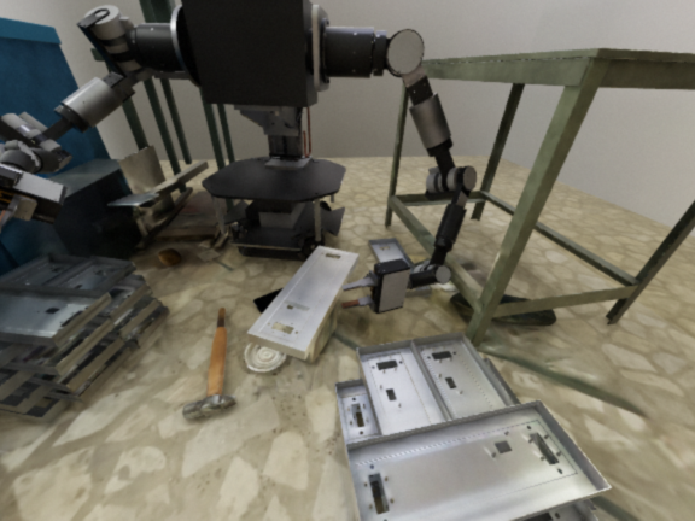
In this picture, how far from the camera is point <637, 259>?
(A) 63.7 cm
(B) 125.5 cm
(B) 125.5 cm
ok so point <480, 265> and the hammer near <217, 372>, which one is further away from the camera in this shot
(A) point <480, 265>
(B) the hammer near <217, 372>
(A) point <480, 265>
I want to know how far the silver metal channel plate near <311, 292> is from the camera.
(A) 67.9 cm
(B) 46.5 cm
(A) 67.9 cm
distance camera the rectangular metal tray near <478, 382>
(A) 38.9 cm
(B) 59.8 cm
(B) 59.8 cm
